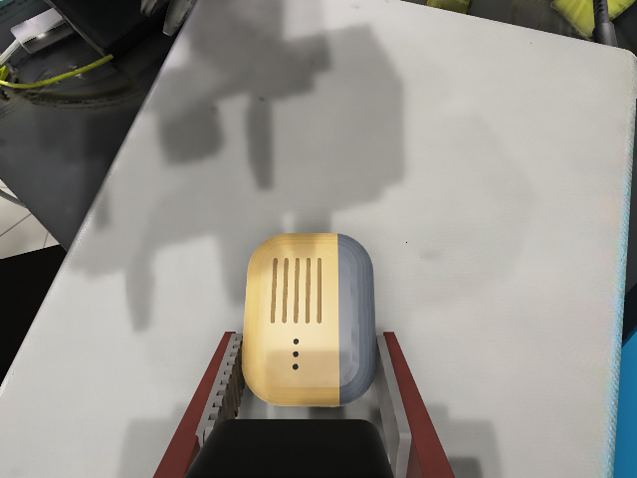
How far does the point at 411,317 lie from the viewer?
0.499 ft

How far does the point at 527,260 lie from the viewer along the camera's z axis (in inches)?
6.25

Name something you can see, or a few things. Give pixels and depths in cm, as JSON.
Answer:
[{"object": "pale yellow earbud case", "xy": [287, 333], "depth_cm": 11.8}]

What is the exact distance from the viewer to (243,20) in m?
0.198

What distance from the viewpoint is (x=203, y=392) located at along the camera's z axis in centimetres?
10.0

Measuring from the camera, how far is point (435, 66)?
0.618 ft

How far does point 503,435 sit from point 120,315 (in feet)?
0.552

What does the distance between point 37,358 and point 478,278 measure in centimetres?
19.6

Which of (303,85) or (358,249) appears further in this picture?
(303,85)

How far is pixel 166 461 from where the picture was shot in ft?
0.265

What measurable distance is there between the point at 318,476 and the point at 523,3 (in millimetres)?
337

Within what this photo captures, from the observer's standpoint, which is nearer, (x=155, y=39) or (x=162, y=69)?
(x=162, y=69)

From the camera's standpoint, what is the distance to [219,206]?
0.549 ft

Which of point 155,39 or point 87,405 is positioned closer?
point 87,405

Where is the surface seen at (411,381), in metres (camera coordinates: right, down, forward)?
(0.028, 0.043, 0.103)

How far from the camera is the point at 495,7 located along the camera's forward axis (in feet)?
0.838

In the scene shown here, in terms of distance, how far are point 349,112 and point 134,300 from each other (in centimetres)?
13.8

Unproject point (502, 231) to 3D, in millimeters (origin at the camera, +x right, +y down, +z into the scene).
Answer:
(86, -4, 163)
